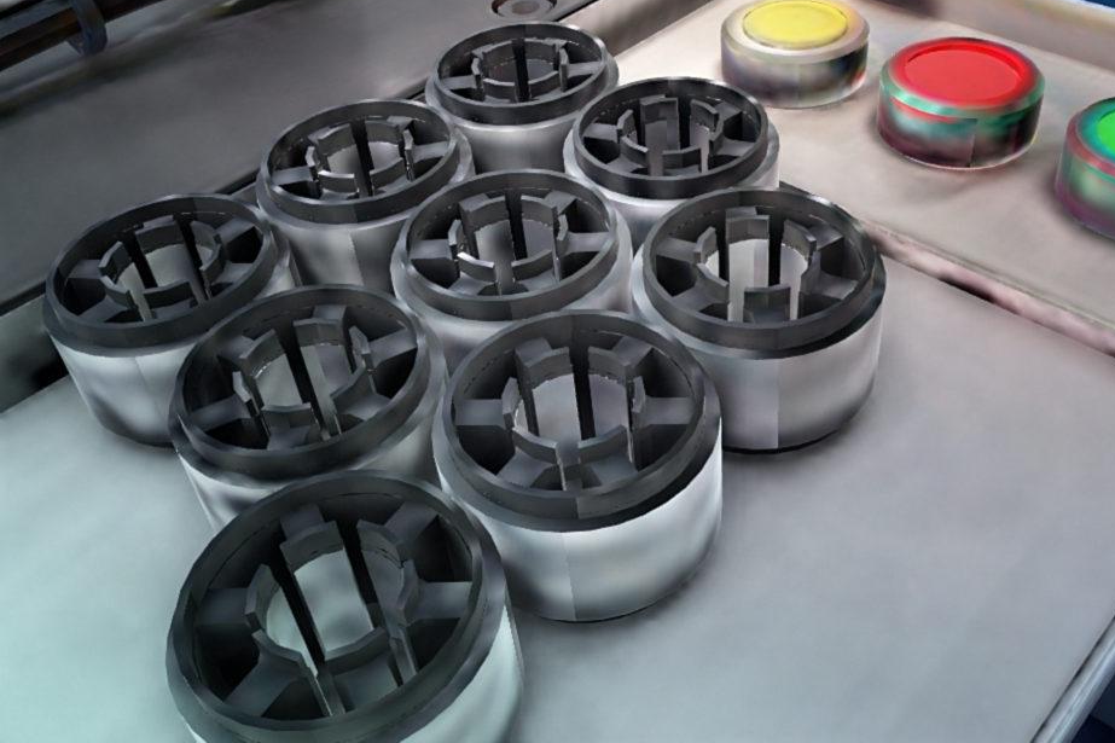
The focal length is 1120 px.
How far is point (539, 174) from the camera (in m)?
0.175
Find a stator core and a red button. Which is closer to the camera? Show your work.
Stator core: pixel (259, 574), depth: about 11.9 cm
Red button: pixel (933, 77), depth: about 20.9 cm
Depths: 11.9 < 20.9
Answer: stator core
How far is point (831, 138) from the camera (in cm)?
21.9
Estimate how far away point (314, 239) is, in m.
0.174
